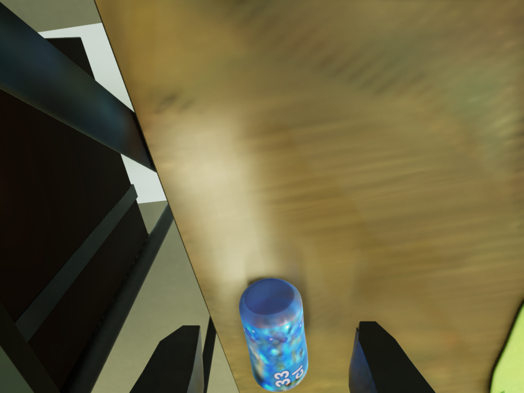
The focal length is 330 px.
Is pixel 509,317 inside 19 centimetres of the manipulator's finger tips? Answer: yes
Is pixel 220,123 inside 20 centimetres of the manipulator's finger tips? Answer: yes
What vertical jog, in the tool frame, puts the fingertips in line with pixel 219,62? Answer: up by 8.7 centimetres
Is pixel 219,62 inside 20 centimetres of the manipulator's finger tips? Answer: yes
